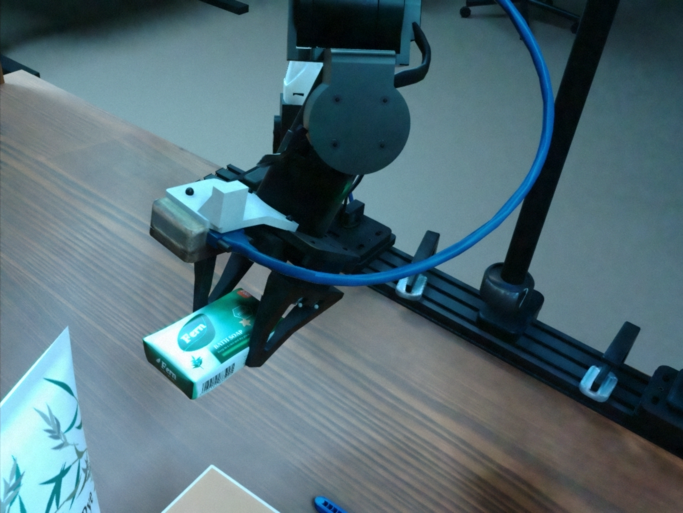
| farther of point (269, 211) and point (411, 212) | point (411, 212) |
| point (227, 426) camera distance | 0.595 m |
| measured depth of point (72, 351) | 0.644 m |
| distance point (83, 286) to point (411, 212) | 1.593 m |
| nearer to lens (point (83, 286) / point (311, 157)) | point (311, 157) |
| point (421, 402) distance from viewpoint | 0.637 m |
